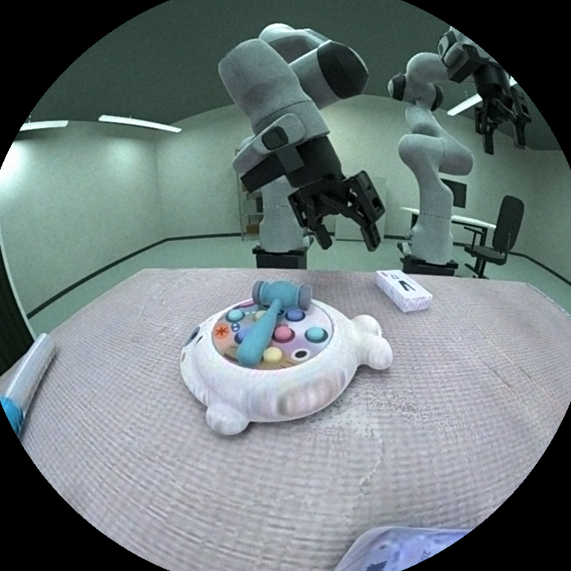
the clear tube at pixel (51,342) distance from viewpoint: 0.204 m
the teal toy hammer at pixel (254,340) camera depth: 0.186 m
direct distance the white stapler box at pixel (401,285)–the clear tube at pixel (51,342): 0.673 m
